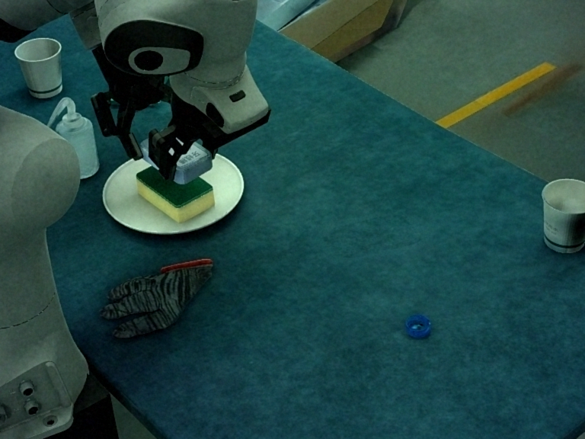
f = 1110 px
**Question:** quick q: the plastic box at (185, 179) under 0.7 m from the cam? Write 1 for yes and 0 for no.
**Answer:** 0

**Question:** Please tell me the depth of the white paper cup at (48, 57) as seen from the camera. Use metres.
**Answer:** about 1.84 m

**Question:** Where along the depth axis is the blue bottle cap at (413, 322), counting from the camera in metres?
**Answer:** about 1.39 m

